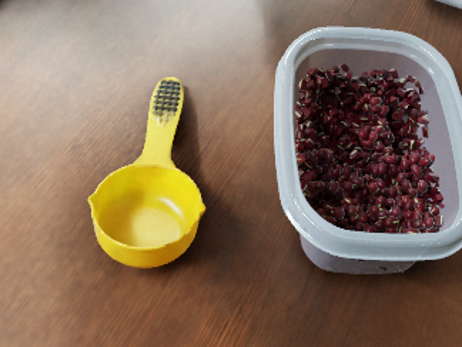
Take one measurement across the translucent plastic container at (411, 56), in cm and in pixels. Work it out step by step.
Actual size: about 15.8 cm
Edge pixels: (361, 27), (389, 272)
Size in pixels = sqrt((389 - 361)^2 + (272 - 27)^2) = 247 px
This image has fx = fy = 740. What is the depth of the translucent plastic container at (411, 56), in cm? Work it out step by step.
Depth = focal length * actual size / size in pixels = 740 * 15.8 / 247 = 47.3 cm
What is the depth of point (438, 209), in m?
0.449
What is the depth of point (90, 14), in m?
0.573
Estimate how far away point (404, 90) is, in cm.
50.5
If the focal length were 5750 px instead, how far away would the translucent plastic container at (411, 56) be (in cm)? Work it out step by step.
Depth = focal length * actual size / size in pixels = 5750 * 15.8 / 247 = 367.8 cm
